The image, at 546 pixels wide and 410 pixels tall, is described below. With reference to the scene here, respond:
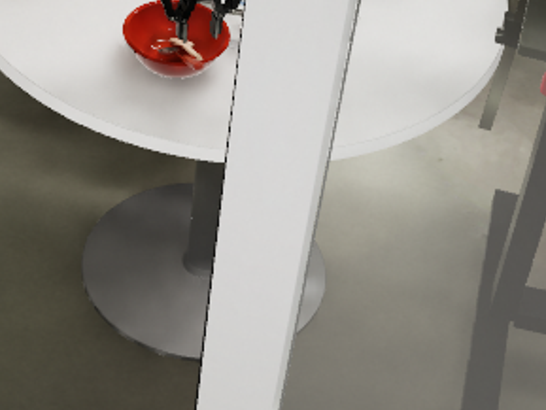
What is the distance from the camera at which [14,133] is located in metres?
3.420

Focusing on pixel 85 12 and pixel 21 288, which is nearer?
pixel 85 12

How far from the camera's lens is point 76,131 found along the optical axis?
11.305 feet

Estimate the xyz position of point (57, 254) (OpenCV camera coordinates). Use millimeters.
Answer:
(-419, 96, 3178)

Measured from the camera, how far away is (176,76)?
2449mm

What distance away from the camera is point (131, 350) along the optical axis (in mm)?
3018

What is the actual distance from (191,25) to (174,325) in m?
0.731

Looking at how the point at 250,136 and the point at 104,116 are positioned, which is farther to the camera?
the point at 104,116

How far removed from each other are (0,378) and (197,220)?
1.523 ft

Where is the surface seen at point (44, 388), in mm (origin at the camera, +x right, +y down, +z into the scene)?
(-410, 329, 2931)

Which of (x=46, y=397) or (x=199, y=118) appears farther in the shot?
(x=46, y=397)

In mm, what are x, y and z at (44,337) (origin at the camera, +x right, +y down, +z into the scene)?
(-422, 245, 3019)

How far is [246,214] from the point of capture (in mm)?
1313

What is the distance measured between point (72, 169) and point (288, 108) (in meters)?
2.170

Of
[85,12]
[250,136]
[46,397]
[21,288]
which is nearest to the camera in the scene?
[250,136]

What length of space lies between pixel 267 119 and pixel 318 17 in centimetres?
10.7

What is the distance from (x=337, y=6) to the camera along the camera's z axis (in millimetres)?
1160

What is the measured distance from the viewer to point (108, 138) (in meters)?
3.439

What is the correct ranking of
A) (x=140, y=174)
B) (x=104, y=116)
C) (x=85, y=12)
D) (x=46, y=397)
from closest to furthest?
(x=104, y=116)
(x=85, y=12)
(x=46, y=397)
(x=140, y=174)

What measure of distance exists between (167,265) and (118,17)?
0.722 metres

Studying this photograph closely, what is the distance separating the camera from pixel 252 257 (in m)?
1.344

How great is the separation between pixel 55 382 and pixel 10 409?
3.91 inches

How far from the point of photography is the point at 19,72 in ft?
8.014
